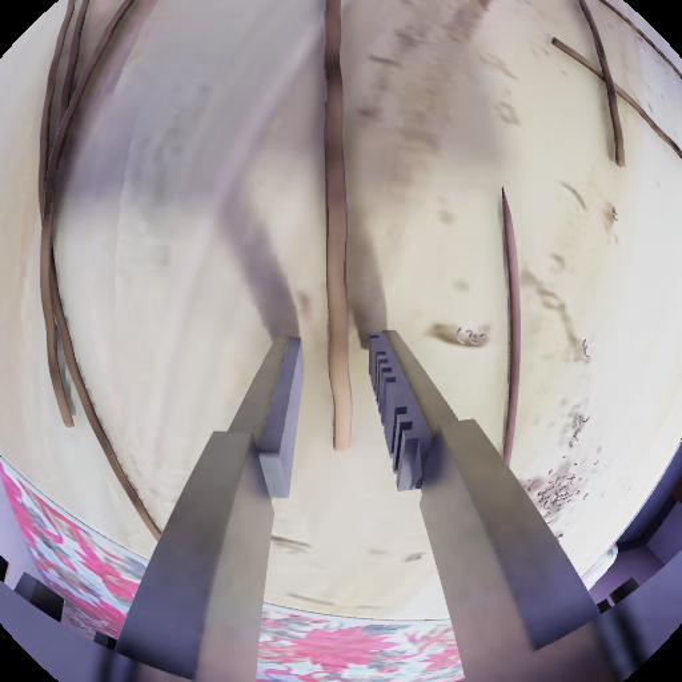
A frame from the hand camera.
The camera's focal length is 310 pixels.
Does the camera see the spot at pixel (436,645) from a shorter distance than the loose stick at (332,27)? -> no
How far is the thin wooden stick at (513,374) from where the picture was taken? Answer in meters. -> 0.090
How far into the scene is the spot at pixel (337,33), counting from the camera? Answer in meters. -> 0.062
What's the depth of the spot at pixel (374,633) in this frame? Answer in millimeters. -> 199
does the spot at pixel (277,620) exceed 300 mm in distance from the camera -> no
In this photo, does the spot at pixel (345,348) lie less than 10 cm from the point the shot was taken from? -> yes
